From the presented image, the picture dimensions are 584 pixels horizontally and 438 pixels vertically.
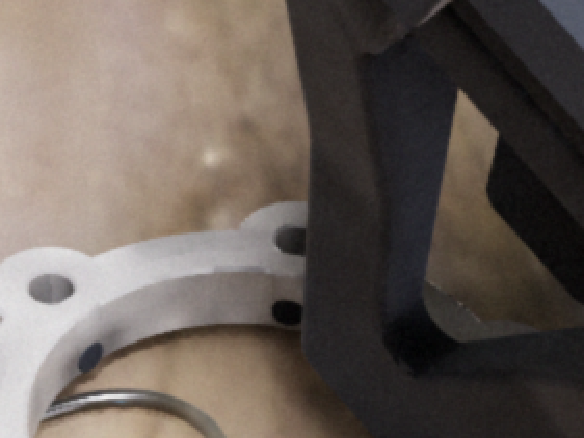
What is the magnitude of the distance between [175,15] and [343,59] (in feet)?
0.355

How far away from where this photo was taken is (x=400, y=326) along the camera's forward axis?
417 mm

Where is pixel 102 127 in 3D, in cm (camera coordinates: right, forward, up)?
(-1.9, 47.3, 0.9)

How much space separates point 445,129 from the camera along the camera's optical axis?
1.312 feet

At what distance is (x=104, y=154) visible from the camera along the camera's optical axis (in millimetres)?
470

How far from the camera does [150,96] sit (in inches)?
18.78

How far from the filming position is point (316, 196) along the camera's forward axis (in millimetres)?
408

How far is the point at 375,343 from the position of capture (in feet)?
1.367

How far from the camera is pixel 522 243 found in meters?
0.461

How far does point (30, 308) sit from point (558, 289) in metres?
0.052

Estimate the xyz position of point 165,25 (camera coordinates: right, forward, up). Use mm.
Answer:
(-13, 485, 20)

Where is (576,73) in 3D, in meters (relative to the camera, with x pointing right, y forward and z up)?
(0.019, 0.328, 0.010)

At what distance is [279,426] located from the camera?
17.39 inches

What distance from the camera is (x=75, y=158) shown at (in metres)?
0.470
